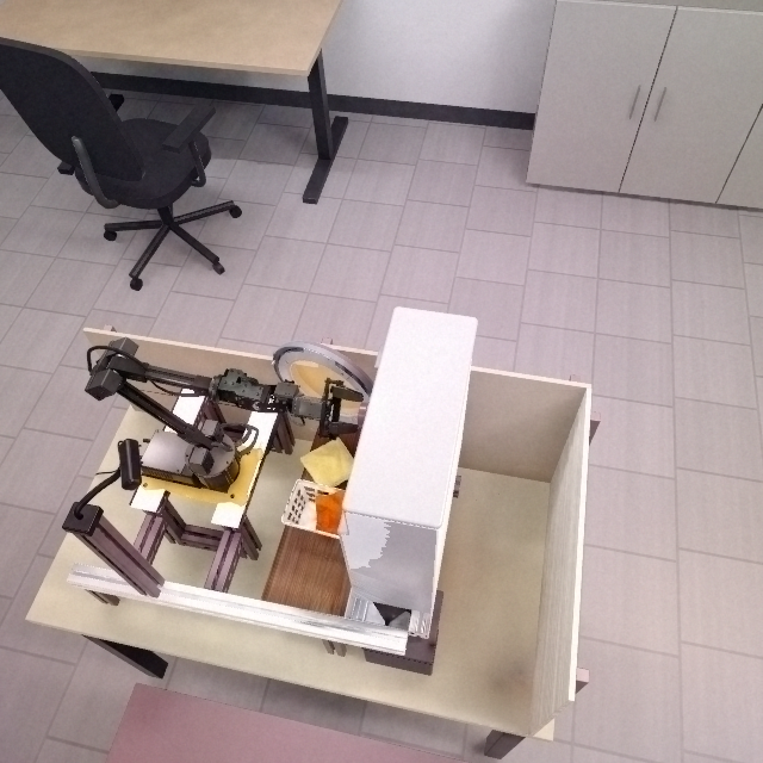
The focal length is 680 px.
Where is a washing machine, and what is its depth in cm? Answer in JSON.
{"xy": [391, 556], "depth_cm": 106.7}
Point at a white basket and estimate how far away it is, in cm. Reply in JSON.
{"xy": [309, 513], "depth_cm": 145.8}
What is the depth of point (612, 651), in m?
2.095
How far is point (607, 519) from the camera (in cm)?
233.4
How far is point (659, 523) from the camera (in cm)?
231.7
